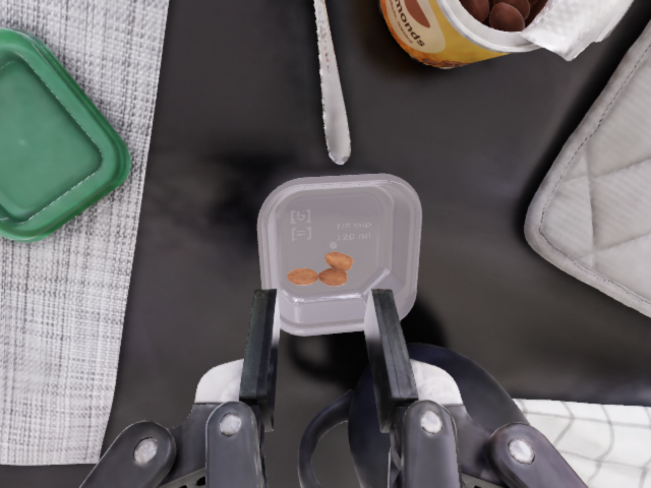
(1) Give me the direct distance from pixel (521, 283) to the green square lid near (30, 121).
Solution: 31.7 cm
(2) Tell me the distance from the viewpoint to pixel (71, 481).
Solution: 26.4 cm
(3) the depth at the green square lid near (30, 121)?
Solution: 18.1 cm
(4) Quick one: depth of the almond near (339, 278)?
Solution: 23.6 cm
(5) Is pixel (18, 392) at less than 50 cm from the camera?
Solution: yep
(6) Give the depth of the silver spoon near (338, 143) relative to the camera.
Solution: 21.4 cm
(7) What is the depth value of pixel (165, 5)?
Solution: 17.9 cm
